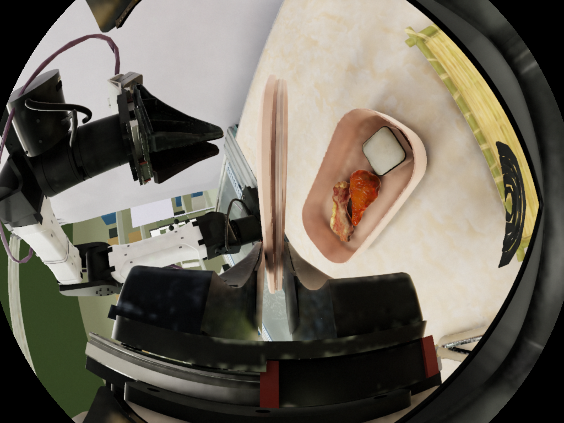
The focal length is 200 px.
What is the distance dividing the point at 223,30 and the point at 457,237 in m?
0.535

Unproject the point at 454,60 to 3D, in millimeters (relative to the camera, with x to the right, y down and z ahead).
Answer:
(151, -133, 96)

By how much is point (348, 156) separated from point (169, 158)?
0.699ft

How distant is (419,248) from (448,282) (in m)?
0.055

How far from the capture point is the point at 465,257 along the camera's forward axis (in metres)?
0.146

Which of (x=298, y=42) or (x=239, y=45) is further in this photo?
(x=239, y=45)

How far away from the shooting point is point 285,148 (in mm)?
78

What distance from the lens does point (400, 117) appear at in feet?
0.580

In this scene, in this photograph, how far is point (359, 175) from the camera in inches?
8.50

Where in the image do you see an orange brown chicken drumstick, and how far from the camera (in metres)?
[361,192], 0.220 metres

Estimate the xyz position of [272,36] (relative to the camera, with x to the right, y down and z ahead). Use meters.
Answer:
(-0.018, -0.345, 0.296)

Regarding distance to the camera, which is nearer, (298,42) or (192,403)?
(192,403)

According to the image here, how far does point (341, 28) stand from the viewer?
0.188 meters

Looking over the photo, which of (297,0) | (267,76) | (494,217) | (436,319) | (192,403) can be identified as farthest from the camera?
(267,76)

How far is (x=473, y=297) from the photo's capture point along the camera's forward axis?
0.448ft

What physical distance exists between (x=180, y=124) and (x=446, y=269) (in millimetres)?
319

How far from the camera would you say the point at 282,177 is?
8.3 centimetres

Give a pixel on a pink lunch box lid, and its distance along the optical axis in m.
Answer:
(270,121), 0.073 m

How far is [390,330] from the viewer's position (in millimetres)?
26

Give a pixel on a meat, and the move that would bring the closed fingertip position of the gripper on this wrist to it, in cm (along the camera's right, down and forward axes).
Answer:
(339, 198), offset (7.9, -3.7, 11.0)
